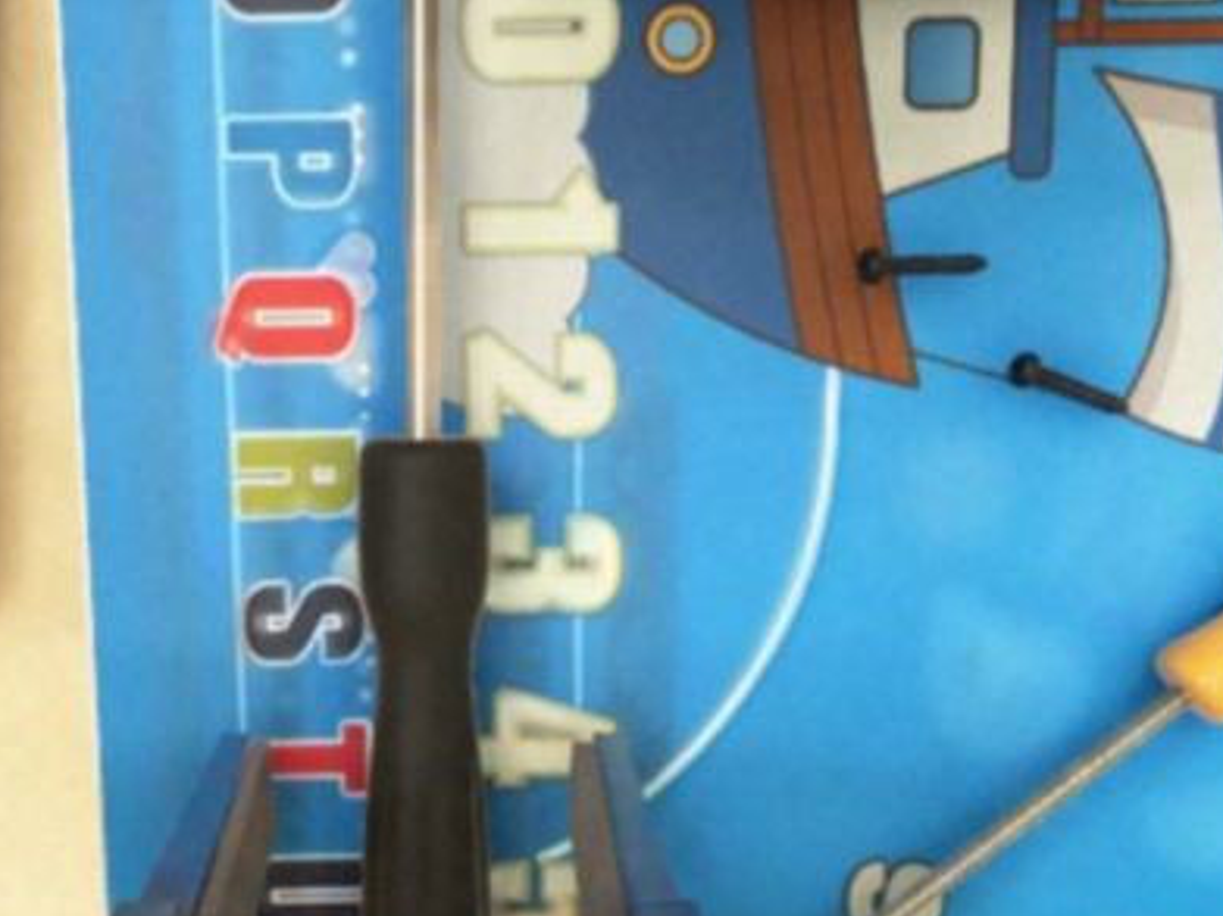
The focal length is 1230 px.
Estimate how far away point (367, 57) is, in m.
0.176
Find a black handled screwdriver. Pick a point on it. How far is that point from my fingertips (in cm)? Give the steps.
Where the fingertips would meet: pixel (422, 784), depth ≈ 17.3 cm
Black handled screwdriver: pixel (423, 567), depth ≈ 16.6 cm
Ahead = object depth - fingertip depth = 16.6 - 17.3 = -0.7 cm
Right of the fingertips ≈ 0.0 cm
Down from the fingertips ≈ -3.1 cm
Straight-line distance = √(ahead² + right² + down²) = √((-0.7)² + 0.0² + (-3.1)²) = 3.2 cm
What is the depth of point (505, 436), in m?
0.183
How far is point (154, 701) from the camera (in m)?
0.188
